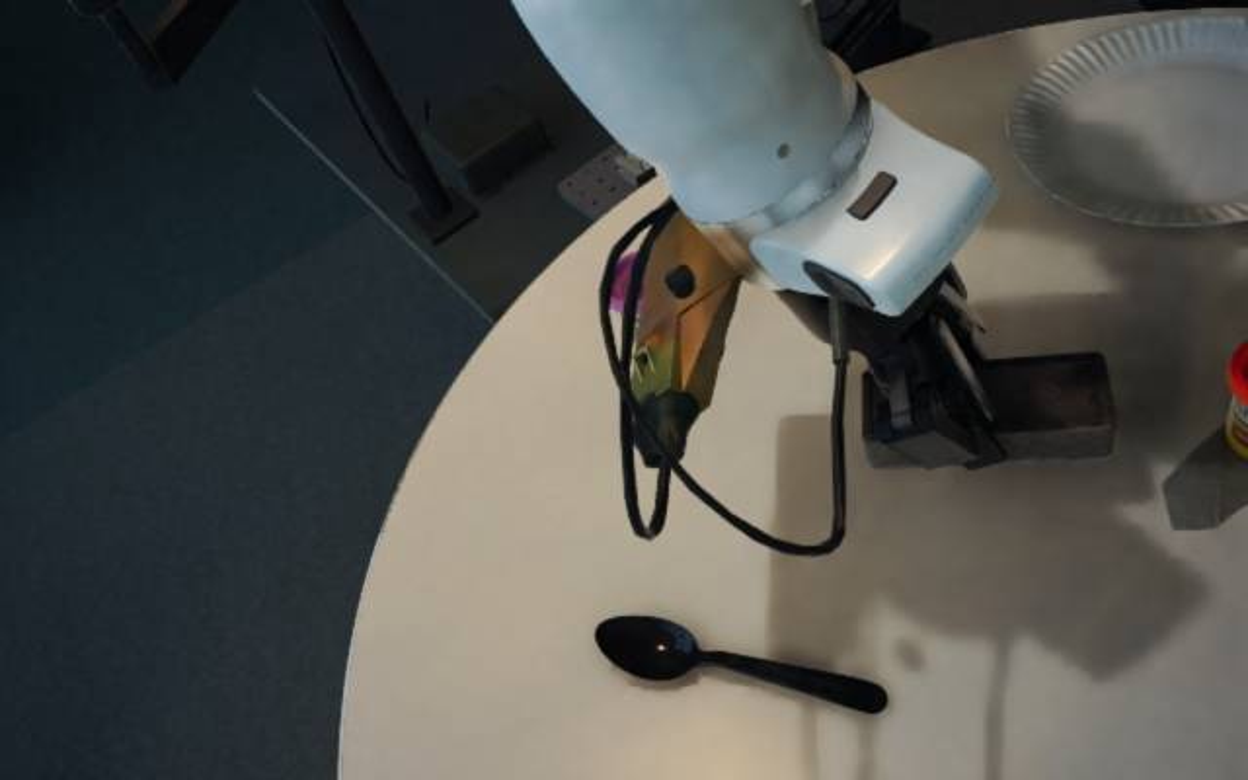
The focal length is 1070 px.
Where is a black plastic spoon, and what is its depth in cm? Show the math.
Pixel: (632, 636)
Edges: (594, 639), (869, 681)
Size in pixels = √((869 − 594)² + (681 − 639)²) = 278 px
Physical size ≈ 14.7 cm
Distance = focal length × physical size / size in pixels = 1070 × 14.7 / 278 = 56.6 cm
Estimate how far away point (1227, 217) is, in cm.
63.8
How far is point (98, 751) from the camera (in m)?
2.016
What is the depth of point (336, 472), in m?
2.297
